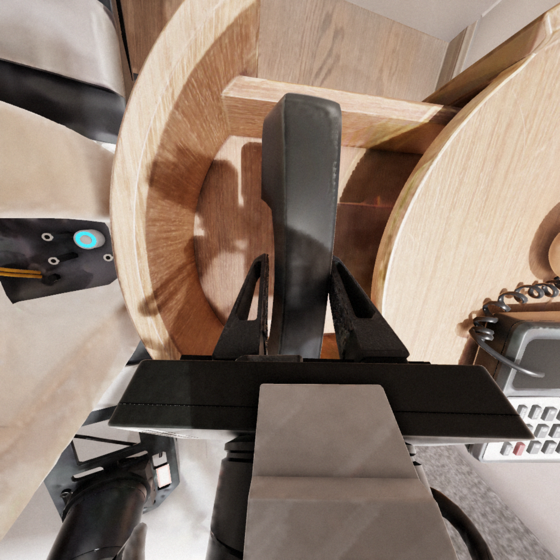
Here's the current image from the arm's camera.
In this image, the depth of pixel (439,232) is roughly 15.0 cm.
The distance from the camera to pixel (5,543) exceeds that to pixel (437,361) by 5.7 cm.
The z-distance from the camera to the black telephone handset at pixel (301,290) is 10.1 cm.
